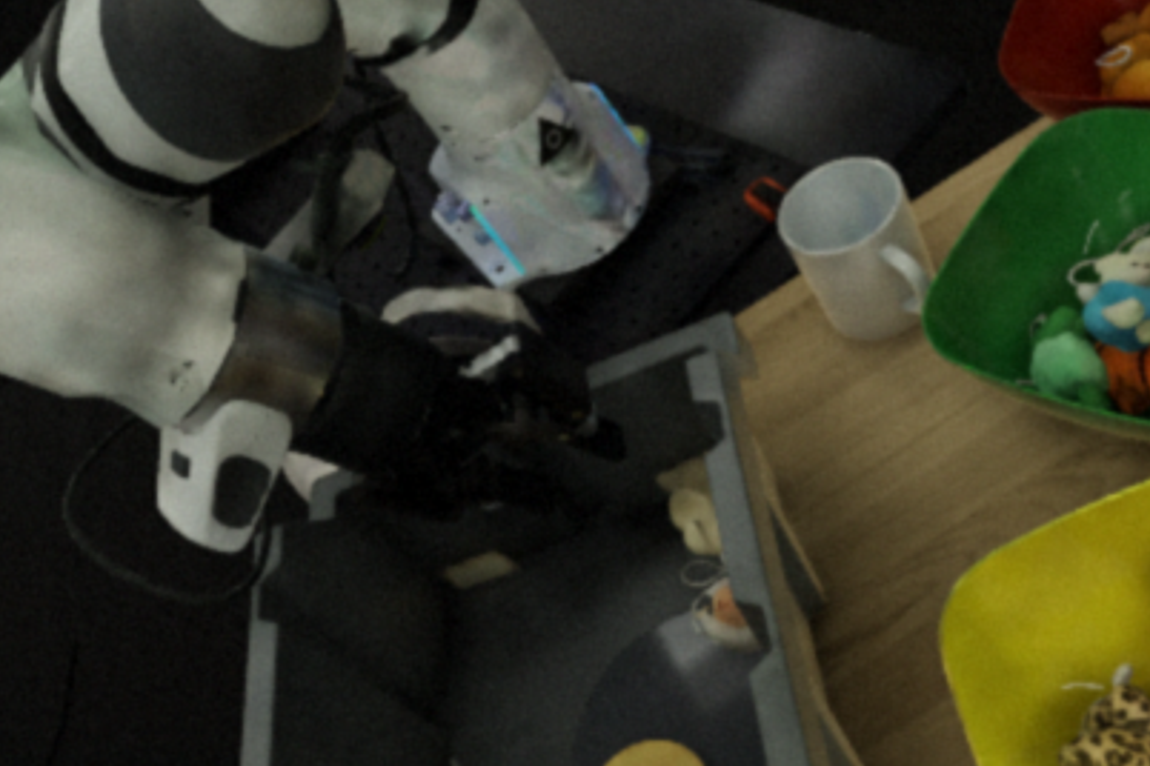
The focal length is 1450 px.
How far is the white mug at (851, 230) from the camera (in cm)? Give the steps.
True size ≈ 11.2 cm
Edge pixels: (821, 168), (902, 331)
Apparent size = √((902 − 821)² + (331 − 168)²) = 182 px
Distance from the camera = focal length × true size / apparent size = 1450 × 11.2 / 182 = 89.2 cm
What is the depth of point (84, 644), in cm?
239.2
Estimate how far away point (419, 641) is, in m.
0.857
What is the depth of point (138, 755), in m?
2.189
